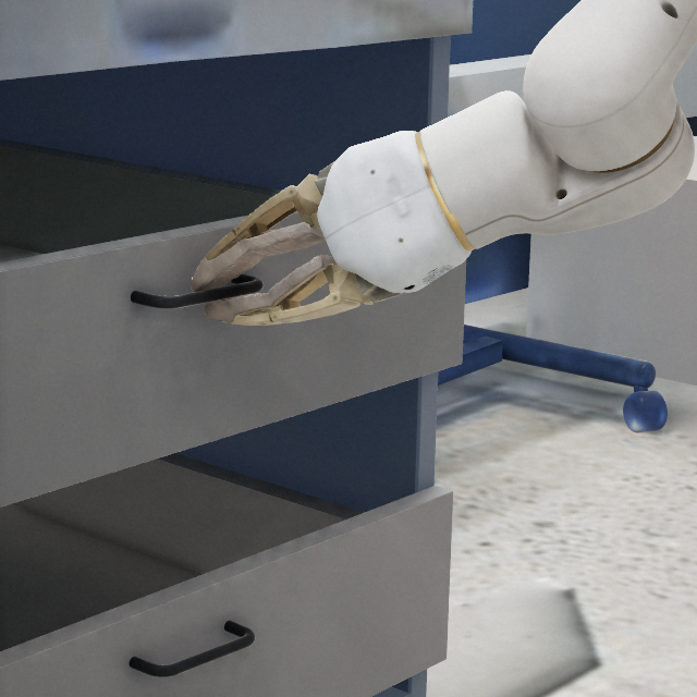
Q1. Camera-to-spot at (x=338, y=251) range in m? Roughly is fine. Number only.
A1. 1.1

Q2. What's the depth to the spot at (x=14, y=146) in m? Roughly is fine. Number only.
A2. 1.7

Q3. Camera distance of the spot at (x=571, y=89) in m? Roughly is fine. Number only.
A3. 1.1

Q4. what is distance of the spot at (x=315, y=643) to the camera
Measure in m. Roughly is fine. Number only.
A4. 1.4

